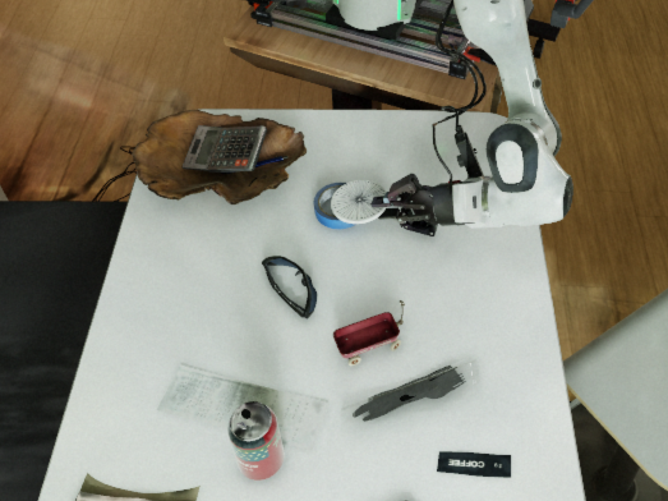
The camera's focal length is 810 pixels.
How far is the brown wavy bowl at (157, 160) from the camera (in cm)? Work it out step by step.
Actual size ≈ 29.7 cm
Edge pixels: (133, 151), (292, 162)
Size in pixels = √((292 − 133)² + (162 − 151)²) = 159 px
Distance from the camera = focal length × actual size ÷ size in pixels = 810 × 29.7 ÷ 159 = 151.3 cm
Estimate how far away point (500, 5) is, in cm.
124.6
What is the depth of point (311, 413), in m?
1.216
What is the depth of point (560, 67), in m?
3.006
